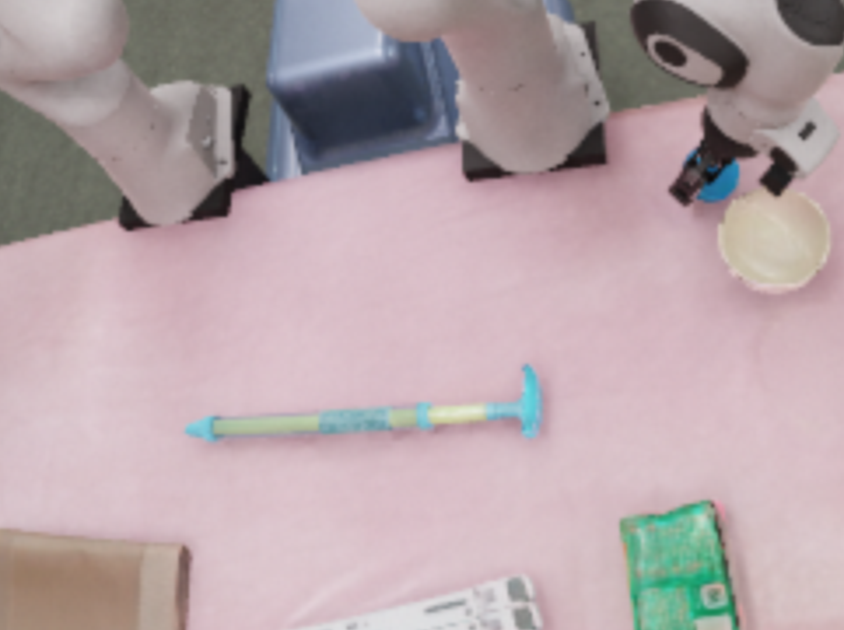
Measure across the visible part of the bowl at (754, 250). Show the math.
Actual size ≈ 11.9 cm
Edges: (718, 241), (829, 241)
Apparent size = 829 − 718 = 111 px
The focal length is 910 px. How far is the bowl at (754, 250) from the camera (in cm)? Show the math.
Distance from the camera = focal length × actual size ÷ apparent size = 910 × 11.9 ÷ 111 = 97.6 cm
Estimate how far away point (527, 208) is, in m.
1.065
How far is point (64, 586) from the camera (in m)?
0.941
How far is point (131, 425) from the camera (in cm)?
104.8
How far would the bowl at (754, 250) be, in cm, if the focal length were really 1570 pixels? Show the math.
Distance from the camera = focal length × actual size ÷ apparent size = 1570 × 11.9 ÷ 111 = 168.3 cm
